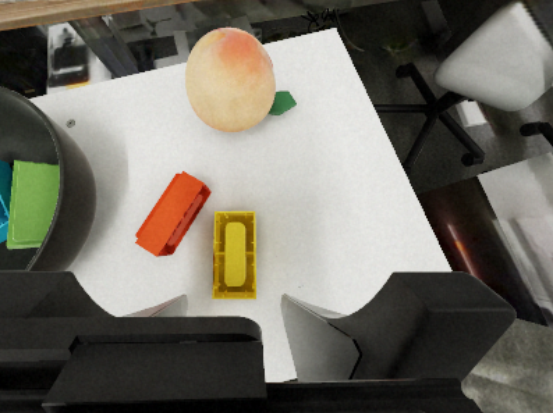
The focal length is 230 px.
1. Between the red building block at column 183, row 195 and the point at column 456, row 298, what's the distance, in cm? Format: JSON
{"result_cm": 15.6}
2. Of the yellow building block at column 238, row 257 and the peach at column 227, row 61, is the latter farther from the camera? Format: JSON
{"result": false}
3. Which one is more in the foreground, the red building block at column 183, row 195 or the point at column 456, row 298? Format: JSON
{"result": "point at column 456, row 298"}
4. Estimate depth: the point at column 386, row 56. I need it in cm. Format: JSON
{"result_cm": 108.8}
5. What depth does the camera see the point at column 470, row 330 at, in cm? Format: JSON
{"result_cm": 5.4}
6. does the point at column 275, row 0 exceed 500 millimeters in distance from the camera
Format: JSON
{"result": true}
